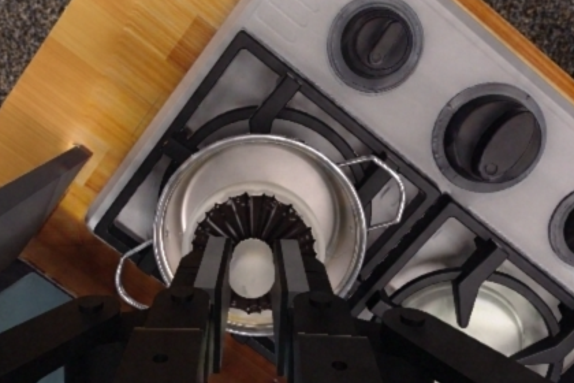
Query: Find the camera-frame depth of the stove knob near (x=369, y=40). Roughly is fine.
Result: Approximately 25 cm.
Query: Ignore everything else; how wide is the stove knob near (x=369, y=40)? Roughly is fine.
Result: I'd say 4 cm.
